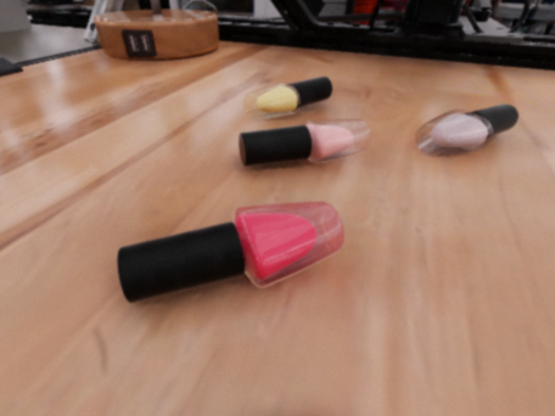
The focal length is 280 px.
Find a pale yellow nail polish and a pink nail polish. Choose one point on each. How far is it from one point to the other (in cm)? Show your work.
Pale yellow nail polish: pixel (259, 107), depth ≈ 16.5 cm
Pink nail polish: pixel (269, 248), depth ≈ 7.4 cm
Difference across the image ≈ 7.1 cm
Depth difference = 16.5 - 7.4 = 9.1 cm
Total distance = √(difference across the image² + depth difference²) = √(7.1² + 9.1²) = 11.5 cm
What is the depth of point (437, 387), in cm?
6.4
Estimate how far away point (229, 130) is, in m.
0.17
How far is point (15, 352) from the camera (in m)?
0.07
